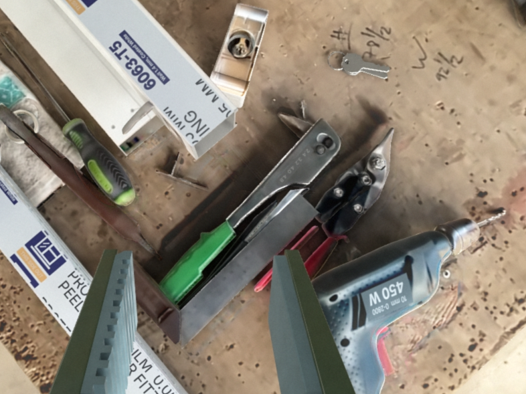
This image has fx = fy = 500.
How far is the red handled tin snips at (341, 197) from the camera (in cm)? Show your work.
Actual span ~ 4.5 cm
Edge pixels: (329, 189), (364, 212)
Span in the image = sqrt((364 - 329)**2 + (212 - 189)**2) = 42 px
Distance = focal length * actual span / span in the image = 500 * 4.5 / 42 = 53.6 cm
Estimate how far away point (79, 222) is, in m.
0.566
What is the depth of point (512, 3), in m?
0.583
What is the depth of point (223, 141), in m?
0.573
